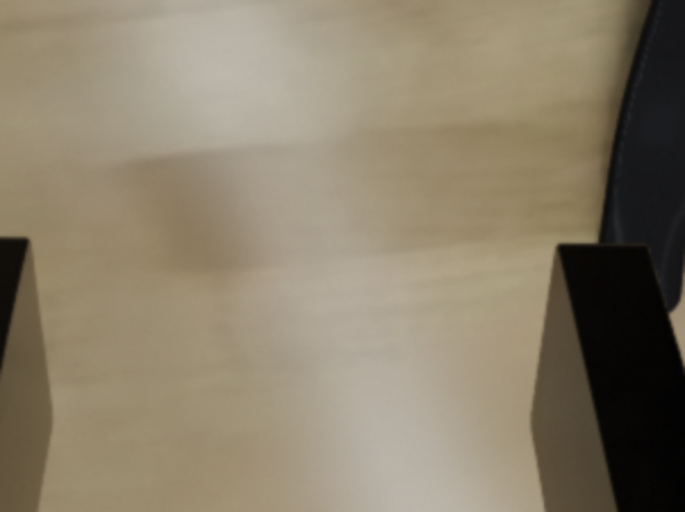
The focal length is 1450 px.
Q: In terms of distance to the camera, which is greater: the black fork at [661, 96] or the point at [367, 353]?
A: The point at [367, 353].
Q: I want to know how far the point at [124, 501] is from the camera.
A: Roughly 299 mm.
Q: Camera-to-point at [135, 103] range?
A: Roughly 239 mm.
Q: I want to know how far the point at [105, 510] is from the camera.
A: Roughly 300 mm.
